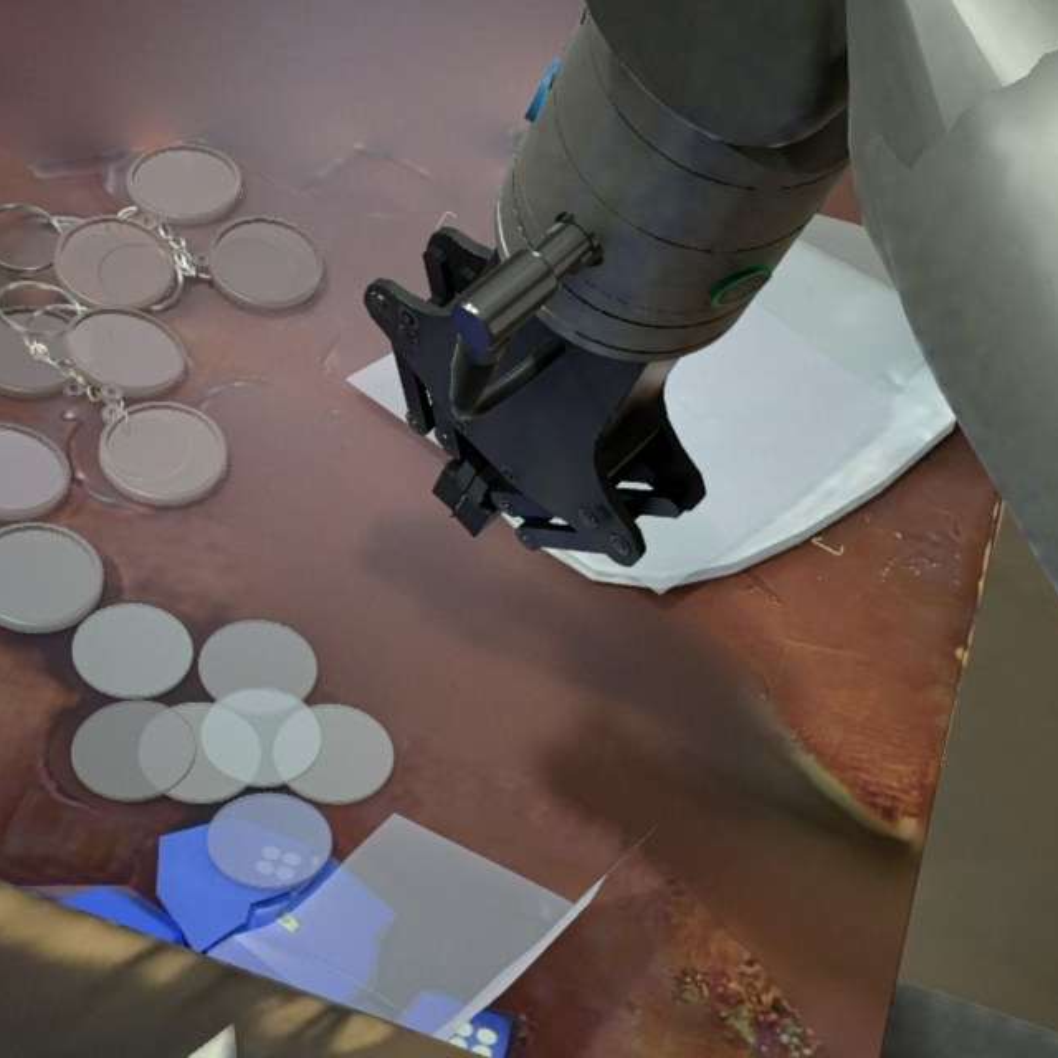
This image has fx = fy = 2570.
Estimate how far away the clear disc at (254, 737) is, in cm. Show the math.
Real span ≈ 3.7 cm
Endpoints: (200, 737), (322, 737)
Apparent span = 322 − 200 = 122 px
Distance from the camera = focal length × real span ÷ apparent span = 2570 × 3.7 ÷ 122 = 77.9 cm
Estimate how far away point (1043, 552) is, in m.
0.351
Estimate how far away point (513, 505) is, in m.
0.627
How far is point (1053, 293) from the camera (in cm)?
34.1
